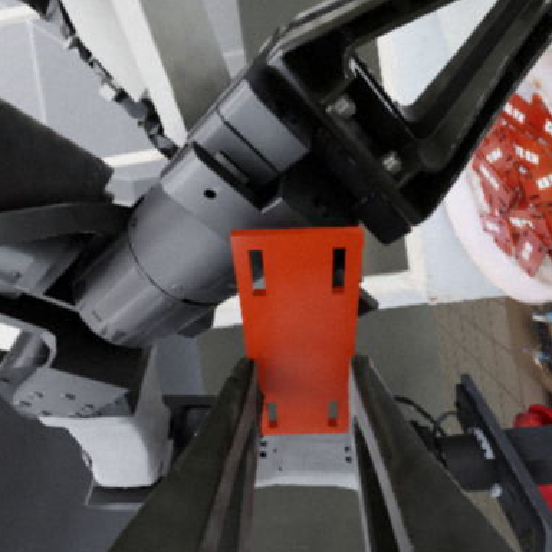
1. How far does the point at (196, 118) lie from the point of view of this shot?
The depth is 0.094 meters.
2. i need the depth for the point at (25, 360)
Around 0.170 meters.
3. Distance of the point at (25, 360) relative to the point at (196, 118)?
Looks like 0.140 meters.
4. Is the point at (549, 413) nearer the camera than the point at (132, 460), or is it the reverse?
The point at (132, 460) is closer.
5. how far between the point at (546, 167) and the point at (132, 460)
I'd say 0.403 meters.
6. Work out how far the point at (383, 220) is from the camera's viewpoint.
Depth: 0.098 meters.
7. Which lies at the greater depth: the point at (546, 167) or the point at (104, 362)?
The point at (546, 167) lies farther out.
8. How far from the point at (383, 220) is the point at (104, 362)?
Around 0.140 meters.
